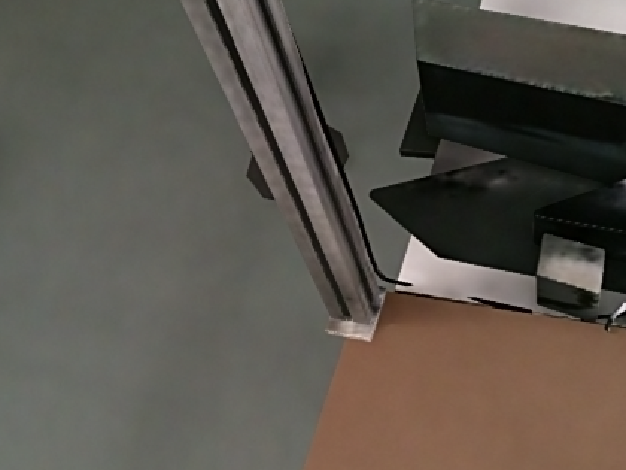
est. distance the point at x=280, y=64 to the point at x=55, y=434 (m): 1.3
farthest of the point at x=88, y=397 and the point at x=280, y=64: point at x=88, y=397
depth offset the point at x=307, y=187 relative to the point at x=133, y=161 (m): -1.5
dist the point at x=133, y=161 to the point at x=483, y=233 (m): 1.4
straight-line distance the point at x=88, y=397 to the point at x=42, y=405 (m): 0.1
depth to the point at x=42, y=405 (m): 1.6
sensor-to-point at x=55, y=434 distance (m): 1.6
